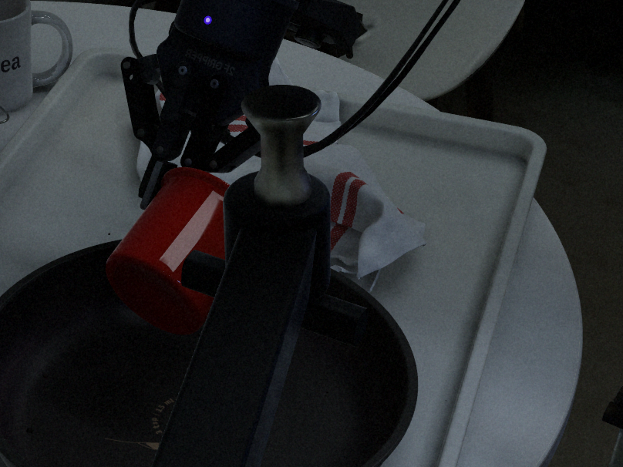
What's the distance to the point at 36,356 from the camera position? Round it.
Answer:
119 centimetres
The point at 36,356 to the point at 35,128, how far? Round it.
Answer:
30 centimetres
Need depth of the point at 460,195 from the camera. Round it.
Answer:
143 centimetres
